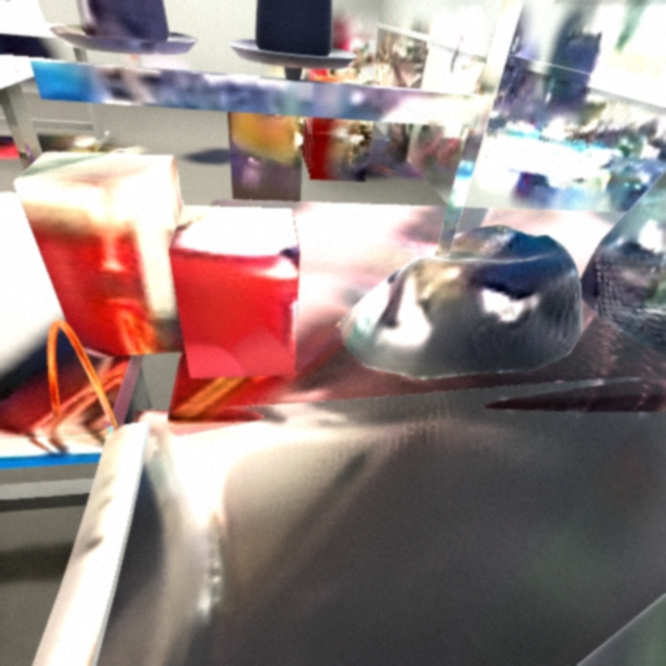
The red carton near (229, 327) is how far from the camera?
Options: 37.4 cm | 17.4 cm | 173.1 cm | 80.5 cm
37.4 cm
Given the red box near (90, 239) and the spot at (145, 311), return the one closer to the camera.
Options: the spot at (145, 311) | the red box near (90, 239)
the red box near (90, 239)
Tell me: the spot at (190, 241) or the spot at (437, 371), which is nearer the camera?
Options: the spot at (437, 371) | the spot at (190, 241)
the spot at (190, 241)
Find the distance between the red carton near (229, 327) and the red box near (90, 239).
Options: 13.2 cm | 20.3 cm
13.2 cm
